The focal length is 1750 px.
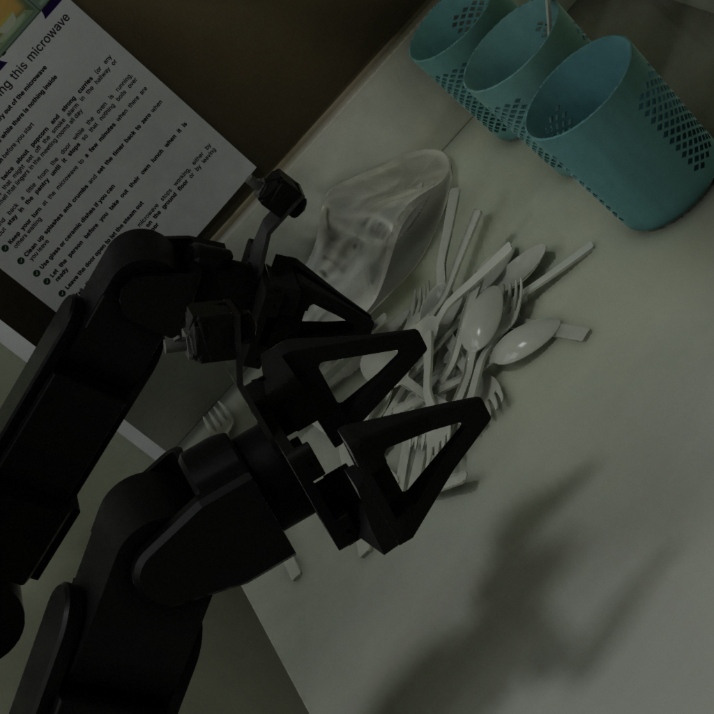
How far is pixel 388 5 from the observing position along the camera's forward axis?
1.49 meters

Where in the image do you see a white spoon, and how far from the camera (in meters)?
(480,336), 1.238 meters

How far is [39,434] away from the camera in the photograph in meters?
1.33

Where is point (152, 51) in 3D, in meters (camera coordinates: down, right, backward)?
(-0.251, -0.168, -1.439)

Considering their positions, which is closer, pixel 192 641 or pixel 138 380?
pixel 192 641

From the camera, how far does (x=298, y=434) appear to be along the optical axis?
55.11 inches

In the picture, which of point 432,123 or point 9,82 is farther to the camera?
point 432,123

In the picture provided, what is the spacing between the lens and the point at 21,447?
133.2cm

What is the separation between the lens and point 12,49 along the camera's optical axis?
1.40 metres

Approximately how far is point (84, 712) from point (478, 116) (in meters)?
0.69

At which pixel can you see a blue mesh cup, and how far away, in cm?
(648, 153), 116.4 cm

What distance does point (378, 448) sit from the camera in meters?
0.87

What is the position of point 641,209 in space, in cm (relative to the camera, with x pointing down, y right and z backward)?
(-10.0, 19.4, -119.3)

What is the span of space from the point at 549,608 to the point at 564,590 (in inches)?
0.53

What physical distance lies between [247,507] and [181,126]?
63.4 centimetres

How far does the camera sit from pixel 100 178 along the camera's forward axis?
1.46 m

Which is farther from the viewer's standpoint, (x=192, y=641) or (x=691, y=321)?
(x=691, y=321)

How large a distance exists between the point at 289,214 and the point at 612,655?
0.47 metres

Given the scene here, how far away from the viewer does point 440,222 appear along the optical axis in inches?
57.04
